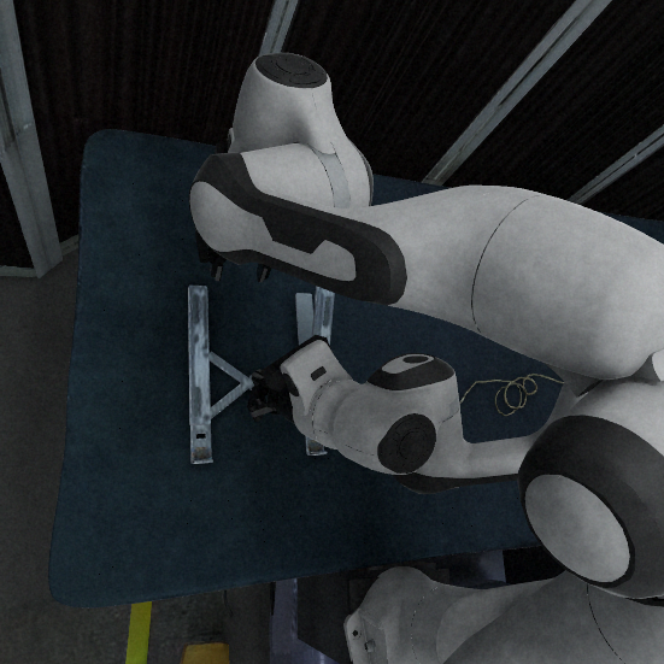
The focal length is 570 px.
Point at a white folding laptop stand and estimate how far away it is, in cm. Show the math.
Pixel: (198, 425)
Endpoints: (189, 374), (243, 374)
Size in the image = 243 - 189 = 54 px
Actual size ≈ 7.9 cm
Depth = focal length × actual size / size in the image = 570 × 7.9 / 54 = 83.4 cm
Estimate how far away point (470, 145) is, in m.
1.648
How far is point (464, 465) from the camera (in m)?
0.706
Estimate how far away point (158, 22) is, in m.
1.014
